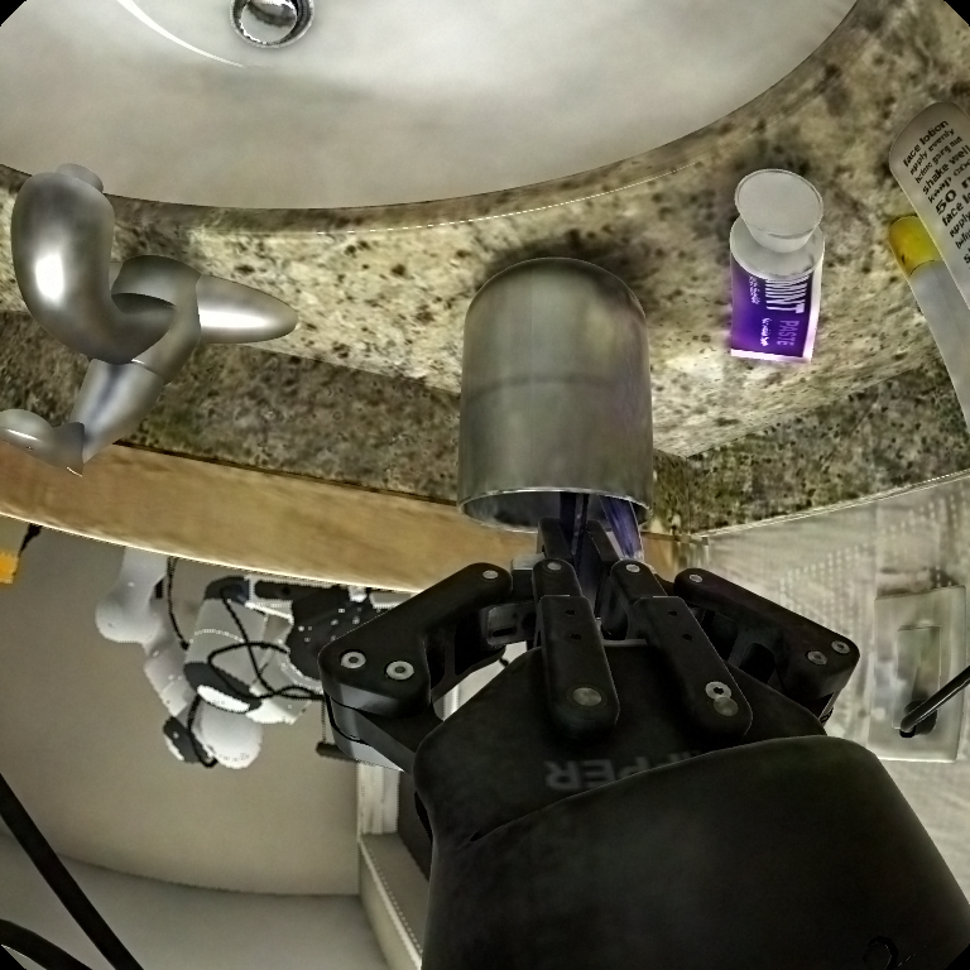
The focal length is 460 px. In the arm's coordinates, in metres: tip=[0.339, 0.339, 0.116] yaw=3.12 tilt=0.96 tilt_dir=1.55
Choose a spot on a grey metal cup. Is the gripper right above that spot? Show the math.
Grey metal cup: at (551, 353)
Where the gripper would land: (567, 398)
Error right in the picture ≈ -0.012 m
Error up in the picture ≈ 0.033 m
Picture right, in the arm's axes = (cos(yaw), sin(yaw)) = (cos(3.12), sin(3.12)) = (-1.000, 0.022)
Picture up, in the arm's axes = (-sin(yaw), cos(yaw)) = (-0.022, -1.000)
Move = error right × picture right + error up × picture up = -0.012 × (-1.000, 0.022) + 0.033 × (-0.022, -1.000) = (0.011, -0.033) m
New position = tip + move = (0.339, 0.339) + (0.011, -0.033) = (0.350, 0.306) m
Length of the move = √(0.011² + (-0.033)²) = 0.035 m
Lined up (within 0.02 m)? 0.035 ≥ 0.02, so no
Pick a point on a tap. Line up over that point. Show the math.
Tap: at (164, 303)
Where the gripper would land: (567, 398)
Error right in the picture ≈ -0.193 m
Error up in the picture ≈ 0.026 m
Picture right, in the arm's axes = (cos(yaw), sin(yaw)) = (cos(3.12), sin(3.12)) = (-1.000, 0.022)
Picture up, in the arm's axes = (-sin(yaw), cos(yaw)) = (-0.022, -1.000)
Move = error right × picture right + error up × picture up = -0.193 × (-1.000, 0.022) + 0.026 × (-0.022, -1.000) = (0.192, -0.030) m
New position = tip + move = (0.339, 0.339) + (0.192, -0.030) = (0.531, 0.309) m
Length of the move = √(0.192² + (-0.030)²) = 0.194 m
Lined up before the move (within 0.02 m)? 0.194 ≥ 0.02, so no
